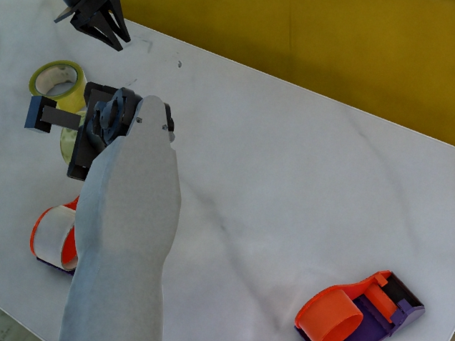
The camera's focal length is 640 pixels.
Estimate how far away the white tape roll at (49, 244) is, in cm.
93.8
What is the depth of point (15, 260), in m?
1.003
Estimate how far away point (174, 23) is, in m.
1.367
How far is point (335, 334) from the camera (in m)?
0.840
